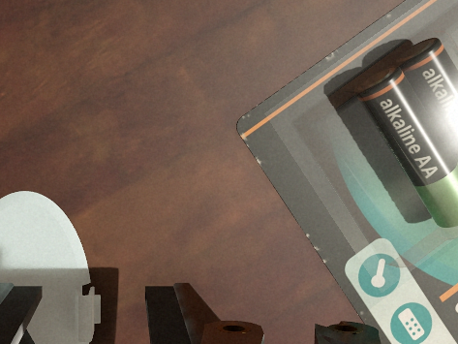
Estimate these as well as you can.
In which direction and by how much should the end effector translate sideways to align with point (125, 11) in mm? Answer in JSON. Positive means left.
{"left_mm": -8}
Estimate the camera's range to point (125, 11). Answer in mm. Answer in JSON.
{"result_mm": 199}
